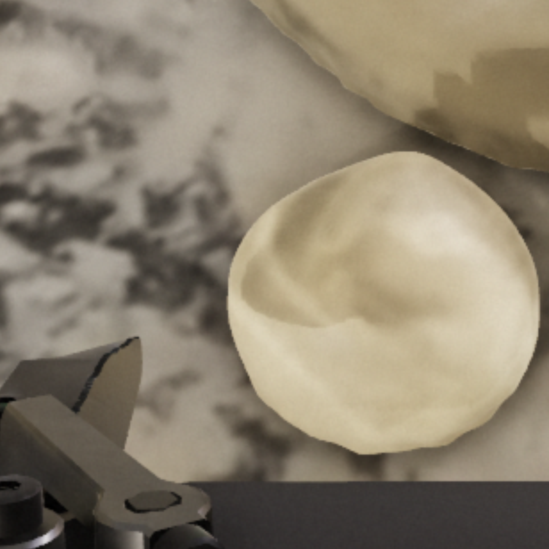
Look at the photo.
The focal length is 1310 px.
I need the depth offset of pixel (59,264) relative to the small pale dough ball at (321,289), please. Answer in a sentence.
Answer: The gap is 4.1 centimeters.
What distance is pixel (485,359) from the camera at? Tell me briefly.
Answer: Looks like 24.9 centimeters.
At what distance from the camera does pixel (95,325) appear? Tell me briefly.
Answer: 28.1 centimeters, roughly.
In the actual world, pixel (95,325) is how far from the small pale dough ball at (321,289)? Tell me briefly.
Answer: Looks like 5.8 centimeters.
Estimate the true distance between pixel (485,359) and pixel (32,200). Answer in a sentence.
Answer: That's roughly 10.9 centimeters.
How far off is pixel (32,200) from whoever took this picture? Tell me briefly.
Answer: Roughly 29.4 centimeters from the viewpoint.
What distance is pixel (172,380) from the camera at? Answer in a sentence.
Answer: I'd estimate 27.5 centimeters.
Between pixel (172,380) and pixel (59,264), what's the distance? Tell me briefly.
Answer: 3.7 centimeters or so.
